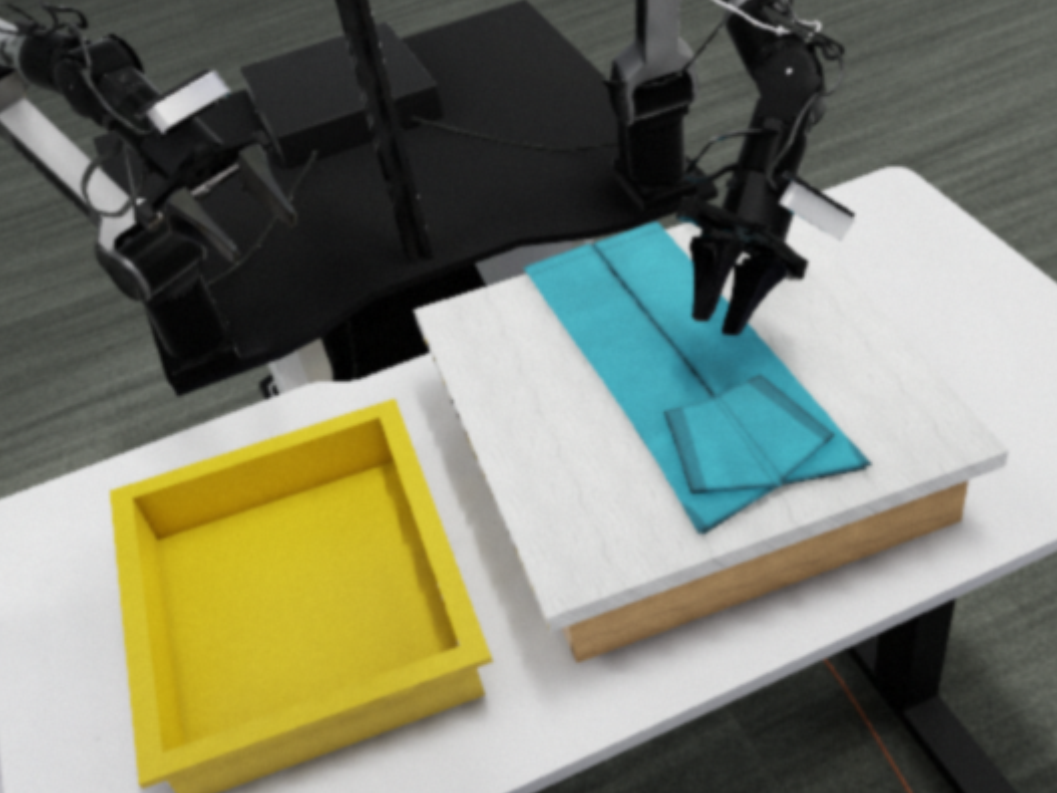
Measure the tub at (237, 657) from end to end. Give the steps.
True span ≈ 30.0 cm
Edge pixels: (126, 655), (447, 538)
Span in pixels = √((447 - 126)² + (655 - 538)²) = 342 px
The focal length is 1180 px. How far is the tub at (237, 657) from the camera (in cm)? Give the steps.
Depth = focal length × true span / span in pixels = 1180 × 30.0 / 342 = 103.5 cm
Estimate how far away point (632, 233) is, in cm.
130.1
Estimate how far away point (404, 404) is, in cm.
133.0
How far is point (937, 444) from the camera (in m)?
1.05
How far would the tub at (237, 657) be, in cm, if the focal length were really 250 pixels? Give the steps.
Depth = focal length × true span / span in pixels = 250 × 30.0 / 342 = 21.9 cm
